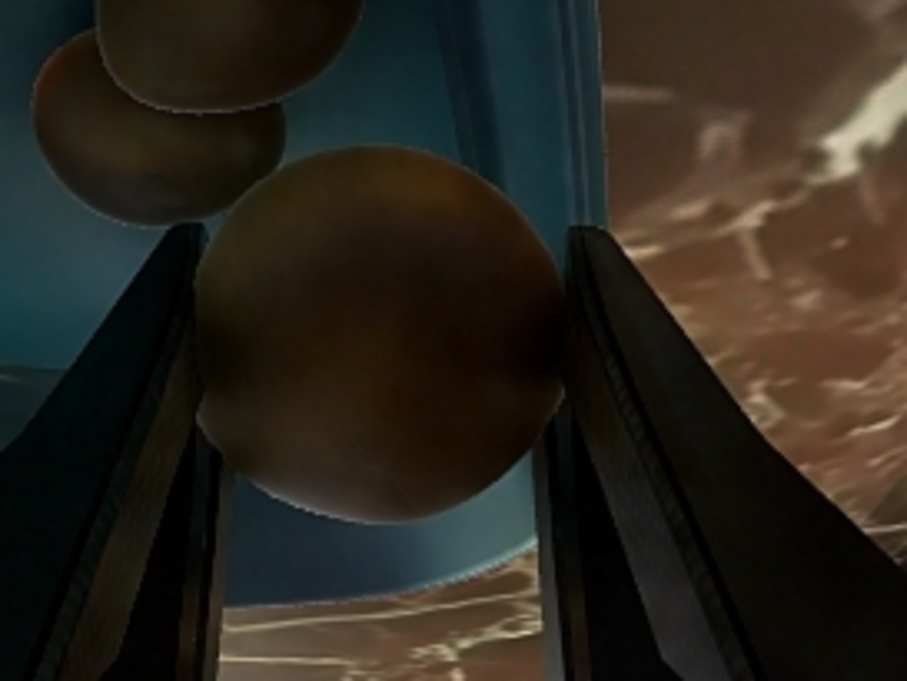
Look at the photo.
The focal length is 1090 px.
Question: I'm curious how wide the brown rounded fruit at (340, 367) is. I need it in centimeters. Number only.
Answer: 3.1

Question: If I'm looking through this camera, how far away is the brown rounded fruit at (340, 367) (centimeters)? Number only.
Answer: 8.4

